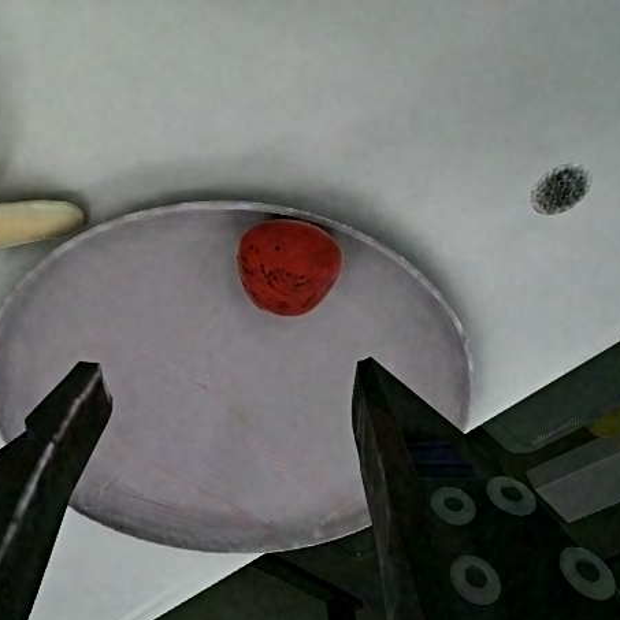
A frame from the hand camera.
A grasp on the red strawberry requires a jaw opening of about four centimetres.
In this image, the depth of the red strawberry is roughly nineteen centimetres.
